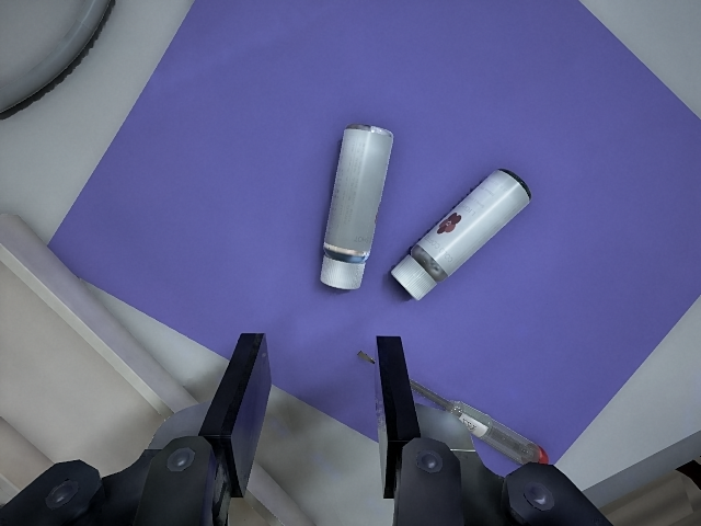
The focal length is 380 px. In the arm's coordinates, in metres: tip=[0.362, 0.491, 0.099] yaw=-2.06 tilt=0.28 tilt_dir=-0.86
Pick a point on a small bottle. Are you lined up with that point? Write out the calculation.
Small bottle: at (368, 186)
Where the gripper would land: (317, 280)
Error right in the image ≈ 0.025 m
Error up in the image ≈ 0.051 m
Image right, in the arm's axes = (cos(yaw), sin(yaw)) = (cos(-2.06), sin(-2.06)) = (-0.470, -0.883)
Image up, in the arm's axes = (-sin(yaw), cos(yaw)) = (0.883, -0.470)
Move = error right × image right + error up × image up = 0.025 × (-0.470, -0.883) + 0.051 × (0.883, -0.470) = (0.033, -0.046) m
Goal = tip + move = (0.362, 0.491) + (0.033, -0.046) = (0.395, 0.445) m
Length of the move = √(0.033² + (-0.046)²) = 0.057 m
Lined up (within 0.02 m)? 0.057 ≥ 0.02, so no
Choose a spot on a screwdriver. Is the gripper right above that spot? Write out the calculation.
Screwdriver: at (510, 438)
Where the gripper would land: (317, 280)
Error right in the image ≈ 0.114 m
Error up in the image ≈ -0.097 m
Image right, in the arm's axes = (cos(yaw), sin(yaw)) = (cos(-2.06), sin(-2.06)) = (-0.470, -0.883)
Image up, in the arm's axes = (-sin(yaw), cos(yaw)) = (0.883, -0.470)
Move = error right × image right + error up × image up = 0.114 × (-0.470, -0.883) + (-0.097) × (0.883, -0.470) = (-0.139, -0.055) m
Goal = tip + move = (0.362, 0.491) + (-0.139, -0.055) = (0.223, 0.436) m
Length of the move = √((-0.139)² + (-0.055)²) = 0.149 m
Lined up (within 0.02 m)? 0.149 ≥ 0.02, so no
